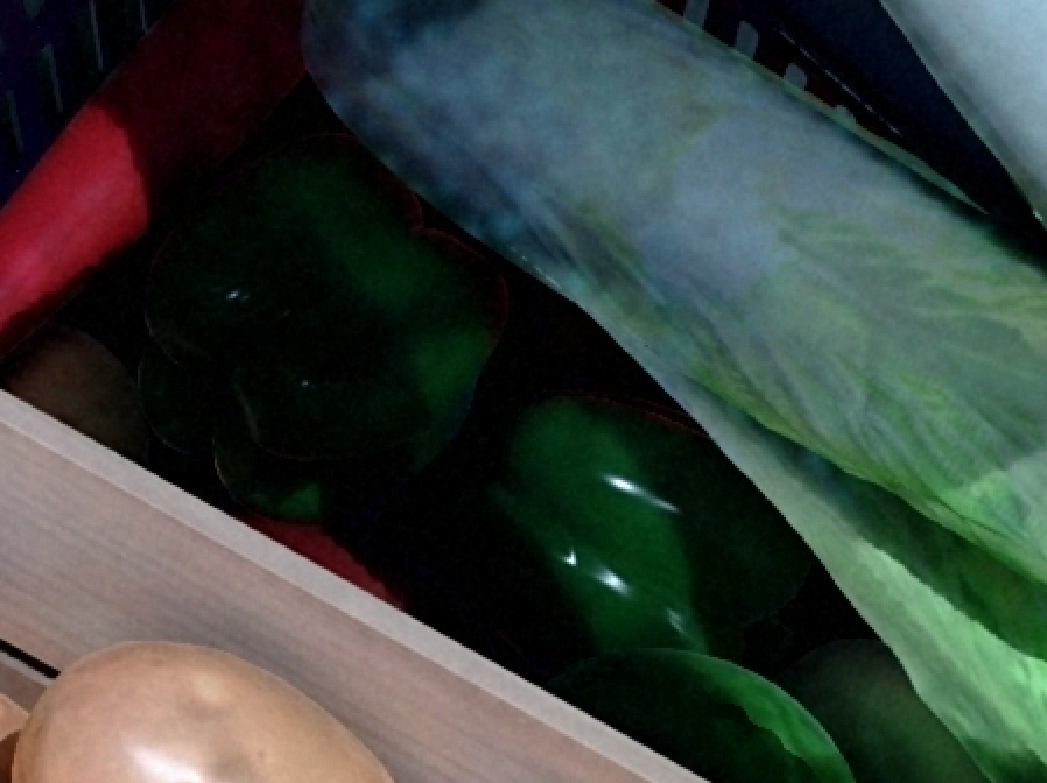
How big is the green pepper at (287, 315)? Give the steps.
Actual size ≈ 8.7 cm
Edges: (182, 215), (435, 454)
Size in the image = √((435 − 182)² + (454 − 215)²) = 348 px
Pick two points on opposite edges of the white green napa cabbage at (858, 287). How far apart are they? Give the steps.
Actual size ≈ 8.2 cm
Edges: (709, 435), (960, 188)
Size in the image = √((960 − 709)² + (435 − 188)²) = 352 px
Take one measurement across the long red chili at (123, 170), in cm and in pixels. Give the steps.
Actual size ≈ 3.2 cm
Edges: (69, 123), (169, 211)
Size in the image = √((169 − 69)² + (211 − 123)²) = 133 px
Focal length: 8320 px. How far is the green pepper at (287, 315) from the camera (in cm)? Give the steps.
Distance = focal length × actual size / size in the image = 8320 × 8.7 / 348 = 208.0 cm
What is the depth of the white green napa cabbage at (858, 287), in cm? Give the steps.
Distance = focal length × actual size / size in the image = 8320 × 8.2 / 352 = 193.8 cm
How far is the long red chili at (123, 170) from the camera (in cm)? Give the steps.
Distance = focal length × actual size / size in the image = 8320 × 3.2 / 133 = 200.2 cm
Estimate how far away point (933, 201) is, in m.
1.93
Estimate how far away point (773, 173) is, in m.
1.92
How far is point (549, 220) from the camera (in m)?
1.94
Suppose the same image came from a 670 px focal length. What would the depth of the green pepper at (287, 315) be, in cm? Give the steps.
Distance = focal length × actual size / size in the image = 670 × 8.7 / 348 = 16.7 cm
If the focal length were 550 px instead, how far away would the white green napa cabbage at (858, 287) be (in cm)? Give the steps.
Distance = focal length × actual size / size in the image = 550 × 8.2 / 352 = 12.8 cm
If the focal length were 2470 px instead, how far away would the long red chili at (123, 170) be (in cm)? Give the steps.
Distance = focal length × actual size / size in the image = 2470 × 3.2 / 133 = 59.4 cm
